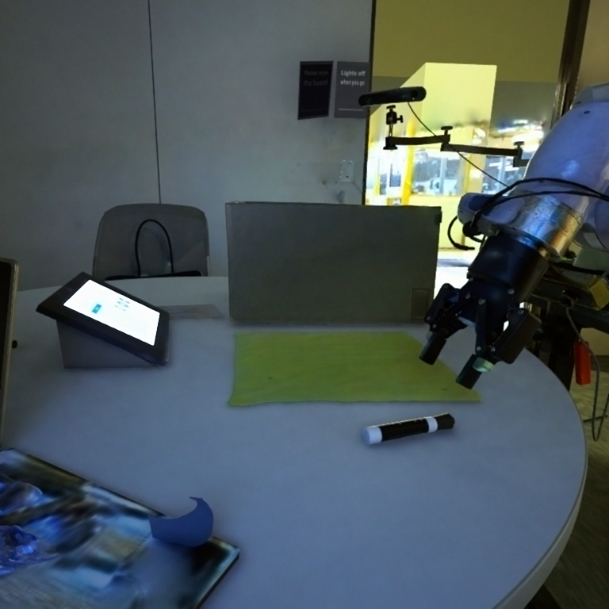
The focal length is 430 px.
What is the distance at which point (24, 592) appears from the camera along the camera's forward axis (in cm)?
29.4

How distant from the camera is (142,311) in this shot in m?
0.875

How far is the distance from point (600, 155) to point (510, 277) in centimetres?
15.9

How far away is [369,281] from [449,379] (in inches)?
13.01

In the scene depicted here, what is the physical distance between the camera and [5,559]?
1.028 feet

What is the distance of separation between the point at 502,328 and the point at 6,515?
0.516 metres

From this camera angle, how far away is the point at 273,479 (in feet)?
1.408

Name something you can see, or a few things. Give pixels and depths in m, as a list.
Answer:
- black tablet (133, 328): 0.755 m
- printed card (177, 312): 1.024 m
- yellow green cloth (381, 363): 0.730 m
- cardboard box (346, 250): 0.923 m

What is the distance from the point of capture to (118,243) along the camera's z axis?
1.565m

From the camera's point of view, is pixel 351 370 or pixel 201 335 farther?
pixel 201 335

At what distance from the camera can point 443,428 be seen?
52.0 cm

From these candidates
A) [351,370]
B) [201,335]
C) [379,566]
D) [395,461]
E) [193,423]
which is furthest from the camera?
[201,335]

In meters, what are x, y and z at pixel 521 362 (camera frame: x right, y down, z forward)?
(0.385, 0.103, 0.759)

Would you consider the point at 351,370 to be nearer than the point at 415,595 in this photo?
No

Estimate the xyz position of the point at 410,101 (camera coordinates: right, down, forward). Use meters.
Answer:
(0.271, -0.521, 1.097)

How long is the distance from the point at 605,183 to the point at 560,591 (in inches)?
45.78

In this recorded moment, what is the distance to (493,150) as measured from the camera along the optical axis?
1241 mm

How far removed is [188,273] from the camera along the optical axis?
59.57 inches
